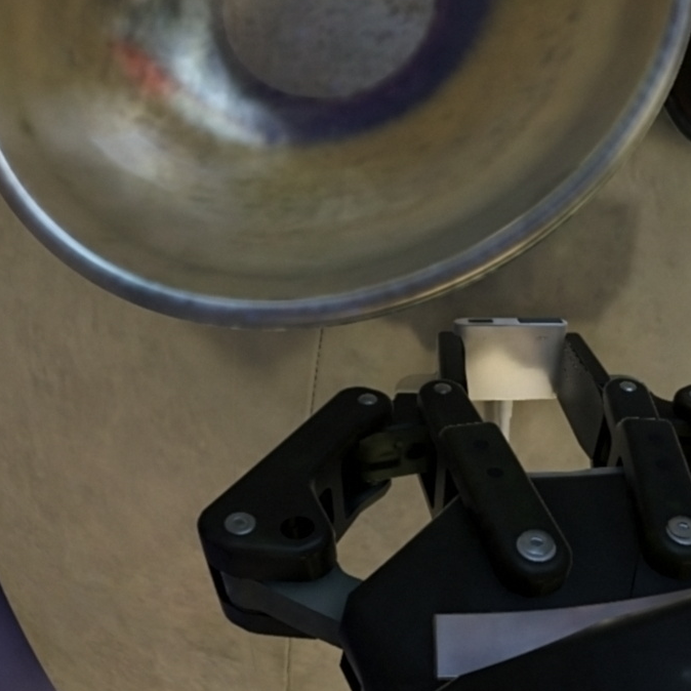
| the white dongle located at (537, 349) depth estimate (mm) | 153 |
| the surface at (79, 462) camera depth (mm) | 231 |
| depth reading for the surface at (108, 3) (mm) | 133 |
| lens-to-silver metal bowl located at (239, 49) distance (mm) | 155 |
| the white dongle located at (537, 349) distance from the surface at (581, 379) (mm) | 23 |
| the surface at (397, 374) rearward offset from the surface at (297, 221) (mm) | 47 |
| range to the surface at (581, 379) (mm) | 133 |
